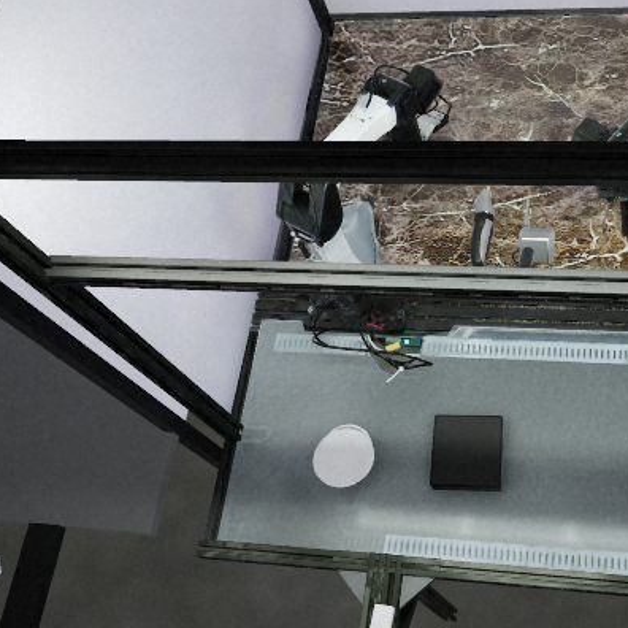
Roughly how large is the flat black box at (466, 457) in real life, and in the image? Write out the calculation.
Actual size ~ 13.2 cm
Edge pixels: (466, 490), (468, 415)
Apparent size = sqrt((468 - 466)**2 + (490 - 415)**2) = 75 px
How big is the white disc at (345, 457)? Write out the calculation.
Actual size ~ 10.8 cm
Edge pixels: (314, 457), (373, 457)
Apparent size = 373 - 314 = 59 px
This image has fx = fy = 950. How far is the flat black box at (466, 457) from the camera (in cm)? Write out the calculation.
Depth = focal length * actual size / apparent size = 950 * 13.2 / 75 = 167.2 cm
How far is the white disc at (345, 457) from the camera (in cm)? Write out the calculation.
Depth = focal length * actual size / apparent size = 950 * 10.8 / 59 = 173.9 cm
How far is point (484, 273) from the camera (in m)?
1.086
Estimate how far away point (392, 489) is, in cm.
171.0
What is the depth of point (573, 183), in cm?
85.0
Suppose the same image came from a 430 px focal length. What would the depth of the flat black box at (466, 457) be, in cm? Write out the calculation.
Depth = focal length * actual size / apparent size = 430 * 13.2 / 75 = 75.7 cm
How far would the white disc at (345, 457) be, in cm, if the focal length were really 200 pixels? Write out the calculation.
Depth = focal length * actual size / apparent size = 200 * 10.8 / 59 = 36.6 cm
